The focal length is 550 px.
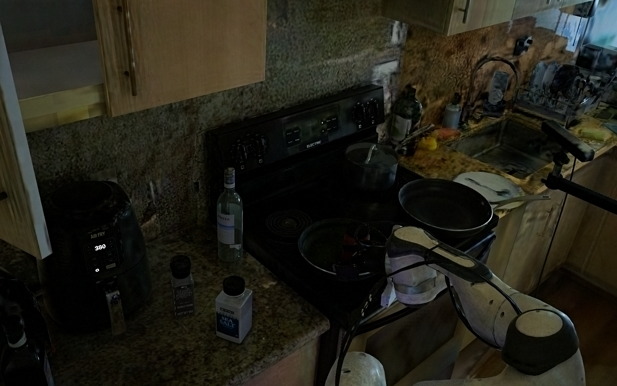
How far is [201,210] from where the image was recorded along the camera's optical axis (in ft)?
6.013

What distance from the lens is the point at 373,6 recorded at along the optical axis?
1.973 meters

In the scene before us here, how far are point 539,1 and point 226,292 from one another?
1.715m

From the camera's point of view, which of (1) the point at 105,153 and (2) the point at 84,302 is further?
(1) the point at 105,153

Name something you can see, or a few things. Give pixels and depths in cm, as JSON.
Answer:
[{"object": "dark spice jar", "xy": [183, 291], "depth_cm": 142.8}, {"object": "air fryer basket", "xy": [86, 309], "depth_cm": 135.2}, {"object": "clear bottle", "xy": [225, 213], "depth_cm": 158.5}, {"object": "black air fryer", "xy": [94, 228], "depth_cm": 126.9}]

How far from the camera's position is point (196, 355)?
1.366m

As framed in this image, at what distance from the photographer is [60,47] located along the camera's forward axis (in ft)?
4.210

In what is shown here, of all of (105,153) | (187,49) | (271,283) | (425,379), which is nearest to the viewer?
(187,49)

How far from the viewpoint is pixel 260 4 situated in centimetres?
126.7

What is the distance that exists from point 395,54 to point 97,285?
1435mm

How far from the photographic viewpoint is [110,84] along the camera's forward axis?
1.105m

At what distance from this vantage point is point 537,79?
9.481 ft

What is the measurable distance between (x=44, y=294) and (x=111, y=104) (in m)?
0.571

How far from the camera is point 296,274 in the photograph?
61.64 inches

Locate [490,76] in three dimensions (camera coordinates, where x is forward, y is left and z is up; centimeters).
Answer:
(276.6, -91.9, 58.7)

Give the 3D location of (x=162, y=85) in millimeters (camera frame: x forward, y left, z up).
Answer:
(1187, 315, 232)

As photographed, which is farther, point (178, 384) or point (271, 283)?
point (271, 283)

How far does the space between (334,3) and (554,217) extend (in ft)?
5.015
